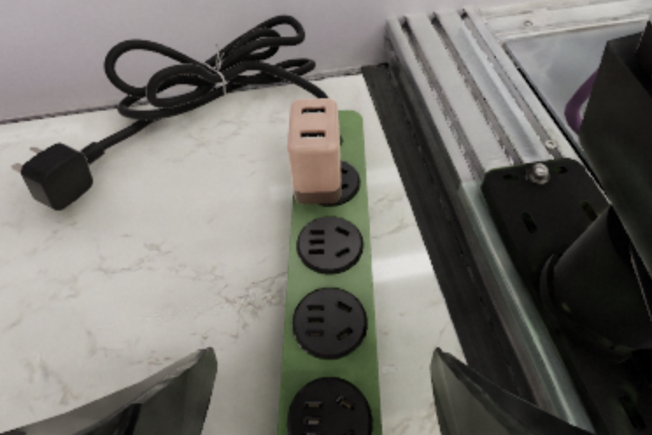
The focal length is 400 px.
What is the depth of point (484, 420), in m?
0.093
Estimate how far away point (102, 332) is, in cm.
23.2
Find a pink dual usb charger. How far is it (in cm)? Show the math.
Location: (309, 162)
Opposite edges: (312, 98), (315, 204)
Span in the image = √((315 − 312)² + (204 − 98)²) = 106 px
Real span ≈ 5.8 cm
Depth = focal length × real span ÷ span in the image = 400 × 5.8 ÷ 106 = 21.9 cm
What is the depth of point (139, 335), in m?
0.230
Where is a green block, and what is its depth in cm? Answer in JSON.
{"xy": [340, 325], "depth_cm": 19.6}
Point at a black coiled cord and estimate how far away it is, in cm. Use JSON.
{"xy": [62, 162], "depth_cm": 25.8}
